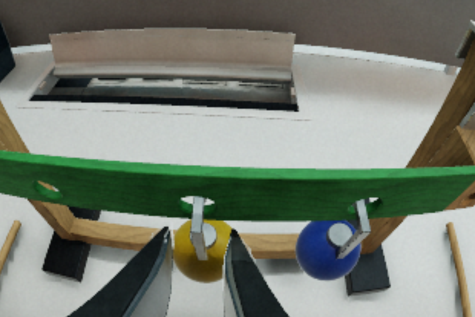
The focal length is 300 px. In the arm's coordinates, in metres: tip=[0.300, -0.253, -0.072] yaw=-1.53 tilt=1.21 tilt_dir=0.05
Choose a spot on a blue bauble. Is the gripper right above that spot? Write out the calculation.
Blue bauble: pixel (340, 245)
Where the gripper would land: (202, 259)
Gap right in the picture: about 0.061 m
Gap up in the picture: about 0.004 m
Picture right, in the arm's axes = (cos(yaw), sin(yaw)) = (cos(-1.53), sin(-1.53)) = (0.041, -0.999)
Picture up, in the arm's axes = (-sin(yaw), cos(yaw)) = (0.999, 0.041)
Move = gap right * picture right + gap up * picture up = 0.061 * (0.041, -0.999) + 0.004 * (0.999, 0.041) = (0.006, -0.061) m
Target = tip + move = (0.300, -0.253) + (0.006, -0.061) = (0.306, -0.314) m
Distance to move = sqrt(0.006^2 + (-0.061)^2) = 0.061 m
Lined up (within 0.02 m)? 0.061 >= 0.02, so no
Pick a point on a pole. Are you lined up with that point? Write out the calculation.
Pole: pixel (451, 235)
Where the gripper would land: (202, 259)
Gap right in the picture: about 0.218 m
Gap up in the picture: about 0.036 m
Picture right, in the arm's axes = (cos(yaw), sin(yaw)) = (cos(-1.53), sin(-1.53)) = (0.041, -0.999)
Picture up, in the arm's axes = (-sin(yaw), cos(yaw)) = (0.999, 0.041)
Move = gap right * picture right + gap up * picture up = 0.218 * (0.041, -0.999) + 0.036 * (0.999, 0.041) = (0.045, -0.216) m
Target = tip + move = (0.300, -0.253) + (0.045, -0.216) = (0.345, -0.469) m
Distance to move = sqrt(0.045^2 + (-0.216)^2) = 0.221 m
Lined up (within 0.02 m)? 0.221 >= 0.02, so no
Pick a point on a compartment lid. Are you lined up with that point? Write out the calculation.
Compartment lid: pixel (106, 46)
Where the gripper would land: (202, 259)
Gap right in the picture: about -0.171 m
Gap up in the picture: about 0.320 m
Picture right, in the arm's axes = (cos(yaw), sin(yaw)) = (cos(-1.53), sin(-1.53)) = (0.041, -0.999)
Picture up, in the arm's axes = (-sin(yaw), cos(yaw)) = (0.999, 0.041)
Move = gap right * picture right + gap up * picture up = -0.171 * (0.041, -0.999) + 0.320 * (0.999, 0.041) = (0.313, 0.184) m
Target = tip + move = (0.300, -0.253) + (0.313, 0.184) = (0.613, -0.069) m
Distance to move = sqrt(0.313^2 + 0.184^2) = 0.363 m
Lined up (within 0.02 m)? 0.363 >= 0.02, so no
